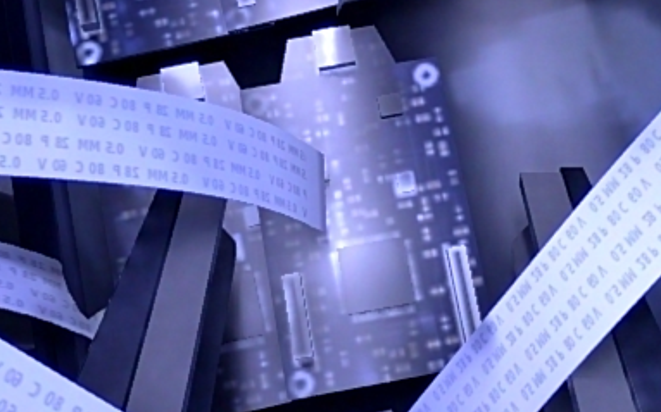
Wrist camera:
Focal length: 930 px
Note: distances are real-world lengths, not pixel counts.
[request] What is the direct line distance between the spot at [561, 245] and the spot at [382, 271]?
[reply] ~0.05 m.
[request] Looking at this photo, what's the depth of the spot at [313, 126]?
[reply] ~0.19 m.
[request] If I'm looking through this camera, how far away is the spot at [387, 395]?
[reply] ~0.19 m.
[request] What distance is the spot at [561, 245] from the camera at?
[reply] ~0.13 m.
[request] Is the separation between the spot at [382, 271] and the camera under 0.1 m? (Y/N)
[reply] N.
[request] For this image, determine the depth of the spot at [344, 28].
[reply] ~0.19 m.
[request] From where this photo was taken, how far away is the spot at [596, 400]?
[reply] ~0.13 m.
[request] Estimate the camera's range to the spot at [396, 61].
[reply] ~0.20 m.
